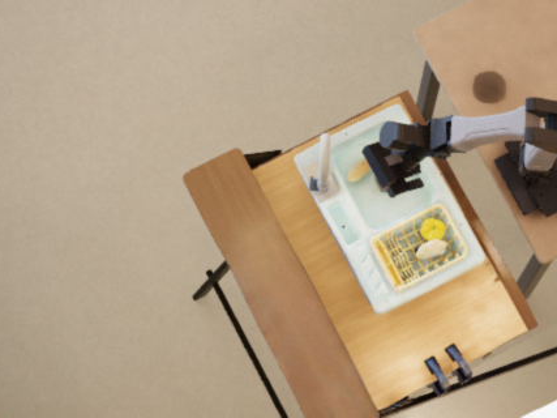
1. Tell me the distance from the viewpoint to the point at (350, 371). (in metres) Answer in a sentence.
The point at (350, 371) appears at a camera distance of 4.25 metres.
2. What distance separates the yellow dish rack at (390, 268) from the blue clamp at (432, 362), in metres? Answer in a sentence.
The straight-line distance between the yellow dish rack at (390, 268) and the blue clamp at (432, 362) is 0.22 metres.
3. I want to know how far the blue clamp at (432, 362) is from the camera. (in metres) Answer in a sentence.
The distance from the camera to the blue clamp at (432, 362) is 4.33 metres.
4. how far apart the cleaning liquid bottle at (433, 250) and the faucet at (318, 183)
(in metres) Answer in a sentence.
The actual distance between the cleaning liquid bottle at (433, 250) and the faucet at (318, 183) is close to 0.28 metres.
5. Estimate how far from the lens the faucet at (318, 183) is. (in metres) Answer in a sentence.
The range from the camera to the faucet at (318, 183) is 4.28 metres.
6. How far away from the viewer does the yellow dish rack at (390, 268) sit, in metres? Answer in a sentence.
The distance between the lens and the yellow dish rack at (390, 268) is 4.34 metres.
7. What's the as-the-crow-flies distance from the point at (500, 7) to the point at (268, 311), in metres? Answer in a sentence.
The vector from the point at (500, 7) to the point at (268, 311) has a length of 0.88 metres.
